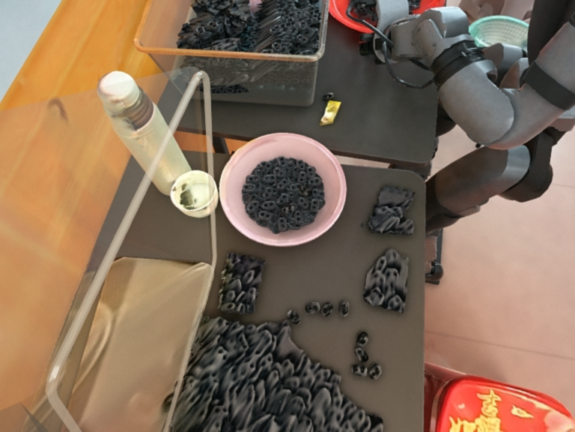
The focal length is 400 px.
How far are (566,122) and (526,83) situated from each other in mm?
304

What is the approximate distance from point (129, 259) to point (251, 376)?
25.8 cm

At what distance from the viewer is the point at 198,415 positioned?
486 millimetres

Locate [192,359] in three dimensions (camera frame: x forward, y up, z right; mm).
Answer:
(522, -189, -125)

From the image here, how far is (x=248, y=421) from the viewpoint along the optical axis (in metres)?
0.50

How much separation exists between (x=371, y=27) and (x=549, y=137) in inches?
14.88

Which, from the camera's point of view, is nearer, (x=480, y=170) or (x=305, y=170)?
(x=305, y=170)

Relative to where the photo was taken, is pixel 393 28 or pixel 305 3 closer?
pixel 393 28

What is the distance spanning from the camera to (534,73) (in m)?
0.42

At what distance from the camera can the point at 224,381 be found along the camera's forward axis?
20.13 inches

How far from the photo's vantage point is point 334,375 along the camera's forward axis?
0.52 m

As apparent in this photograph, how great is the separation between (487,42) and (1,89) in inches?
53.76

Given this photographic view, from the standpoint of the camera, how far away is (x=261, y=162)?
0.65 m

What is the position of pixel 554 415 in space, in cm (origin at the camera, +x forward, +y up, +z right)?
(74.1, -37.3, 49.8)

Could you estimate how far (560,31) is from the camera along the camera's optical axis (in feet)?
1.31

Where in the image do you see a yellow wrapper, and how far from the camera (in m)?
(331,112), 0.691 m

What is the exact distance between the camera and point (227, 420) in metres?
0.49

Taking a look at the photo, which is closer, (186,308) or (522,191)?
(186,308)
